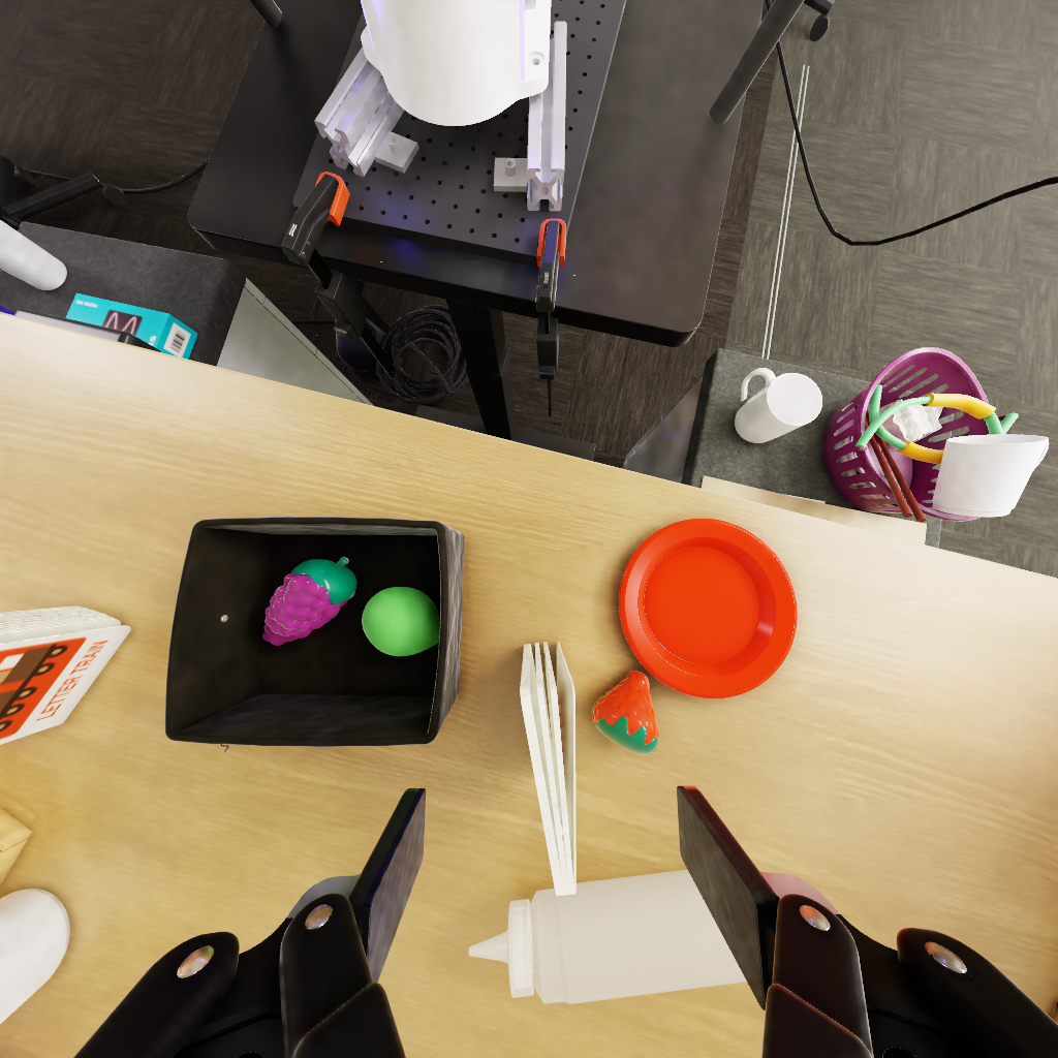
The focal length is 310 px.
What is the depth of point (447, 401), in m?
1.100
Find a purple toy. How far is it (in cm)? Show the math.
Pixel: (291, 603)
Opposite edges: (263, 638), (349, 561)
Size in the image = sqrt((349 - 263)^2 + (638 - 561)^2) = 115 px
Real size: about 8.2 cm
Depth = focal length * real size / size in the image = 310 * 8.2 / 115 = 22.1 cm
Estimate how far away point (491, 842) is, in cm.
23.9
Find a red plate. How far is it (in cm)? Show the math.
Pixel: (708, 587)
Opposite edges: (708, 518), (708, 698)
Size in the image = 698 - 518 = 180 px
Real size: about 13.7 cm
Depth = focal length * real size / size in the image = 310 * 13.7 / 180 = 23.6 cm
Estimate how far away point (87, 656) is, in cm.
24.0
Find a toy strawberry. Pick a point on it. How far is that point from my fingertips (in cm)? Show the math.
Where the fingertips would meet: at (548, 791), depth: about 11.8 cm
Toy strawberry: at (630, 707), depth: about 21.5 cm
Ahead = object depth - fingertip depth = 21.5 - 11.8 = 9.7 cm
Right of the fingertips: about 6.3 cm
Down from the fingertips: about 2.3 cm
Straight-line distance = sqrt(ahead^2 + right^2 + down^2) = sqrt(9.7^2 + 6.3^2 + 2.3^2) = 11.8 cm
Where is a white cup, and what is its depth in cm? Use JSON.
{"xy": [978, 477], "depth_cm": 34.2}
